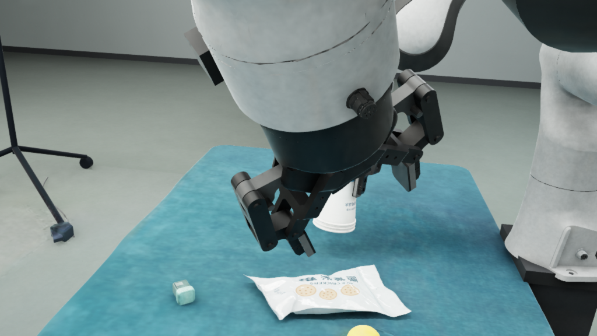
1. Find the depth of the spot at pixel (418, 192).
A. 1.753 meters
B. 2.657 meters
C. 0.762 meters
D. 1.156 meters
D
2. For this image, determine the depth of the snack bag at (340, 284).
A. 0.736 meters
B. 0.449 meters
A
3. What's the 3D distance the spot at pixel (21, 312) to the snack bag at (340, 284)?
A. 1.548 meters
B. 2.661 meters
A
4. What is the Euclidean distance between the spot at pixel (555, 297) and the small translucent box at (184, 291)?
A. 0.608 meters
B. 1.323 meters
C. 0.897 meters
A
